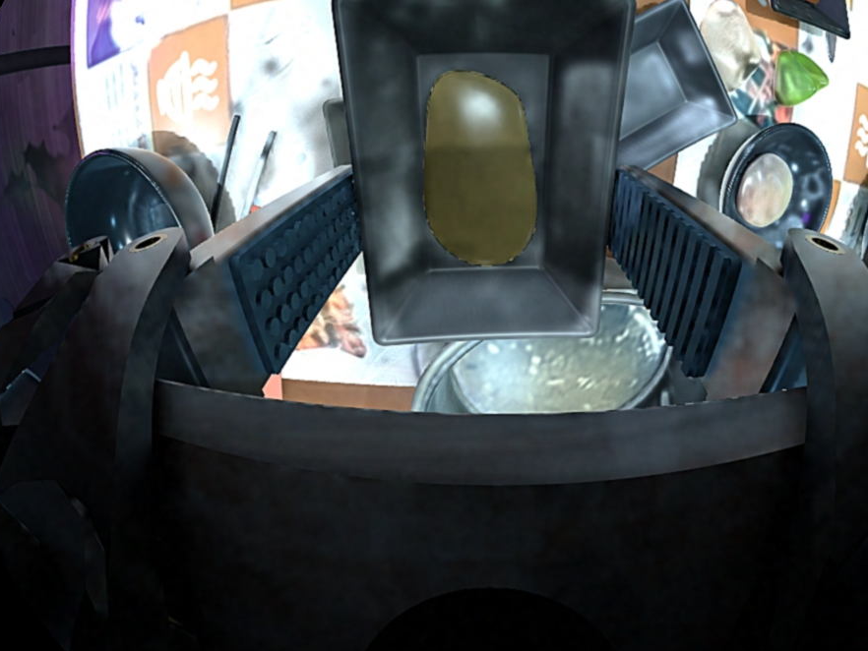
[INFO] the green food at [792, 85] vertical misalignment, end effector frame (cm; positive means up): +5.6
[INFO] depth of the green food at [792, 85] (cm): 14.6
